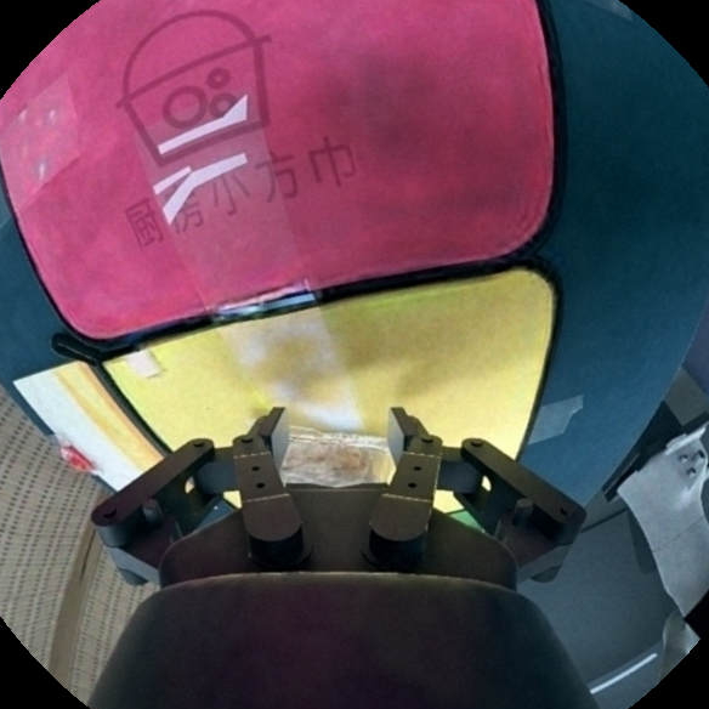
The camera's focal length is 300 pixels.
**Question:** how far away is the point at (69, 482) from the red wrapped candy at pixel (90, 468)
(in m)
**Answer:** 0.370

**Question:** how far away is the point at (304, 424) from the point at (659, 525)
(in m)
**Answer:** 0.548

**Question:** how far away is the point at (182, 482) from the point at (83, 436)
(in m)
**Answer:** 0.233

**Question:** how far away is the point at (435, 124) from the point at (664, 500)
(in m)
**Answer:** 0.566

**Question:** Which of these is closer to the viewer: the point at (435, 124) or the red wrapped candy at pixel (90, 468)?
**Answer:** point at (435, 124)

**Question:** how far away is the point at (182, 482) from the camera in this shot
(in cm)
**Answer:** 8.2

